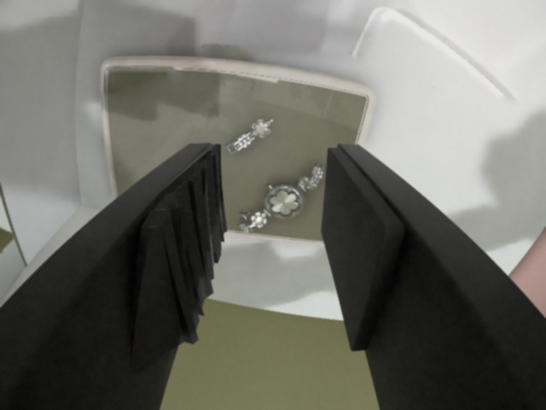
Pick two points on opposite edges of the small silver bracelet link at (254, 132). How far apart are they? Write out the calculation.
True size ≈ 3.7 cm
Endpoints: (227, 153), (272, 119)
Apparent size = √((272 - 227)² + (153 - 119)²) = 56 px
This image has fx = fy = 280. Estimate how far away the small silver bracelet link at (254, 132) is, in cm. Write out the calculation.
Distance = focal length × true size / apparent size = 280 × 3.7 / 56 = 18.5 cm
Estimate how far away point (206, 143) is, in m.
0.07
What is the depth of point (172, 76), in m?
0.16
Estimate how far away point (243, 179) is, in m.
0.20
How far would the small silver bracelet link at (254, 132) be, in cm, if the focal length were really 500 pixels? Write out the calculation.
Distance = focal length × true size / apparent size = 500 × 3.7 / 56 = 33.0 cm
